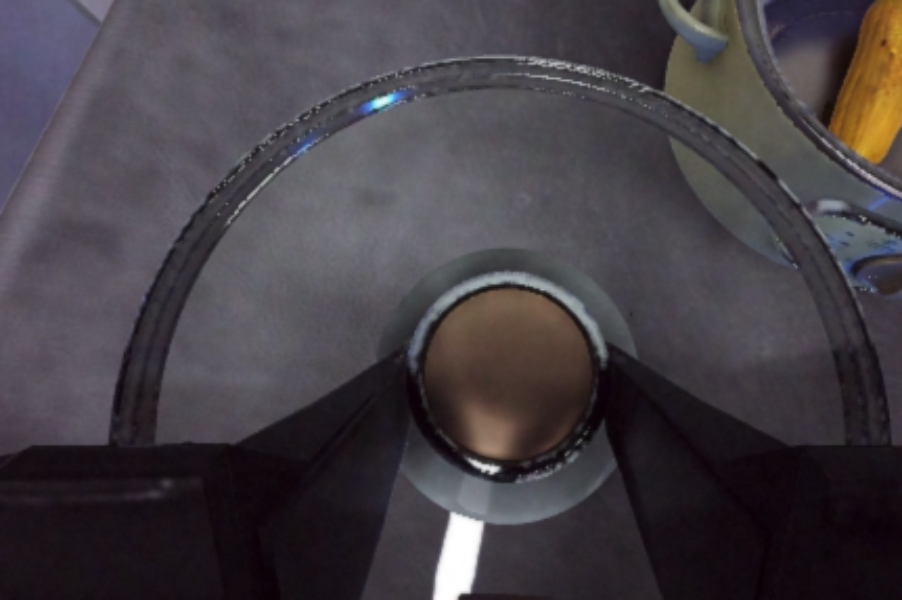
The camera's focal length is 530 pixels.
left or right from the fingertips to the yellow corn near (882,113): Right
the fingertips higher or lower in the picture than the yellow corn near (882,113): Lower
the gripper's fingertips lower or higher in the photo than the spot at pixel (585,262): Lower
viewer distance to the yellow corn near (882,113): 30.6 cm
